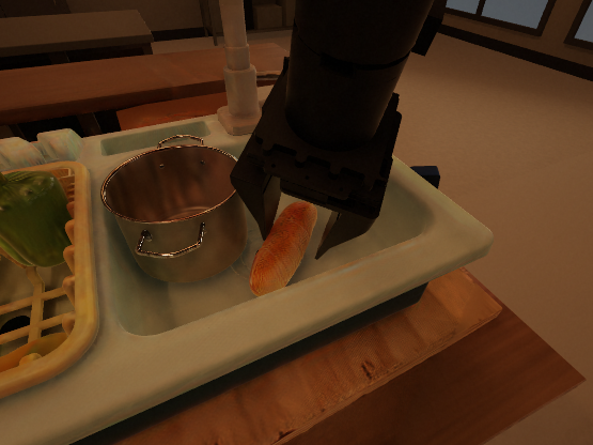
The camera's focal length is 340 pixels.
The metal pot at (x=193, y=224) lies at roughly 8.6 inches from the camera.
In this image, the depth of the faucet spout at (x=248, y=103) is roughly 12.5 inches.
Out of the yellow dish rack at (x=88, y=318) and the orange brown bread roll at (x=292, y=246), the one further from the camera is the orange brown bread roll.
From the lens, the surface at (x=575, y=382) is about 9.0 inches away.
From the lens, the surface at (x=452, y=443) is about 8.0 inches away.
